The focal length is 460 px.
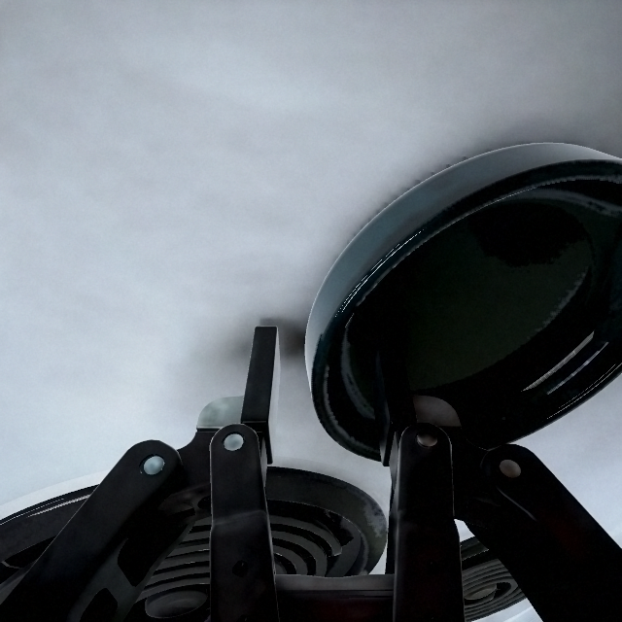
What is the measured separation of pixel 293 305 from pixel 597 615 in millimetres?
104

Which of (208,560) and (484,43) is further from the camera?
(208,560)

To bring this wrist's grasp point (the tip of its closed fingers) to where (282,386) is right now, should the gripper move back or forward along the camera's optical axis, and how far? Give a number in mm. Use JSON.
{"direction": "forward", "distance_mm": 21}

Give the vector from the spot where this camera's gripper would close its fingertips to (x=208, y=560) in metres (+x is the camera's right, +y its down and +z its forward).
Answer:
(-0.055, 0.110, 0.073)

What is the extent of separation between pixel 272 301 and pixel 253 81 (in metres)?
0.065

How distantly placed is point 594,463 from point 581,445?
34 mm

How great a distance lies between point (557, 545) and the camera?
0.093m

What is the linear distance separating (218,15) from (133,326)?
0.283 ft

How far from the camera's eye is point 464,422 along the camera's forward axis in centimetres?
19.5

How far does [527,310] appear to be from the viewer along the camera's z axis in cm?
16.9

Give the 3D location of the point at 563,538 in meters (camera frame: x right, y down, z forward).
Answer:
(0.051, 0.046, 0.093)

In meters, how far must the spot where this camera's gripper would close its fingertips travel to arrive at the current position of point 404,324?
0.029

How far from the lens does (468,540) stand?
12.60 inches

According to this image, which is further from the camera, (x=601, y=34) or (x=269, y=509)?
(x=269, y=509)

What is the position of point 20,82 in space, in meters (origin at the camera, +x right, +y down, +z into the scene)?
(-0.059, -0.047, 0.094)

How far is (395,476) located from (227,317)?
0.068 metres

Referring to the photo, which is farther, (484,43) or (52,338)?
(52,338)

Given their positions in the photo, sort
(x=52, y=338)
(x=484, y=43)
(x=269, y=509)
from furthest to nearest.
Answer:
(x=269, y=509) → (x=52, y=338) → (x=484, y=43)

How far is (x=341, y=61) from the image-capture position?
0.347ft

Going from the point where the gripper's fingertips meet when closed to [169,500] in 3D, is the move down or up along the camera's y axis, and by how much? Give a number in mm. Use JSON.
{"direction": "down", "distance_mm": 32}

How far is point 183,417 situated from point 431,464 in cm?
10.0

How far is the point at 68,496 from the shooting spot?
181mm

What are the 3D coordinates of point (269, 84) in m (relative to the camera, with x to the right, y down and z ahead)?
(-0.009, -0.052, 0.105)

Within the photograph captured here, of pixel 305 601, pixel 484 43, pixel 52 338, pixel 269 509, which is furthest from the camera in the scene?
pixel 269 509

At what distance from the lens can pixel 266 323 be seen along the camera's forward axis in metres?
0.151

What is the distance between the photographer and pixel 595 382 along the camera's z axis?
0.591 ft

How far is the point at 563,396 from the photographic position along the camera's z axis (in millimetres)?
187
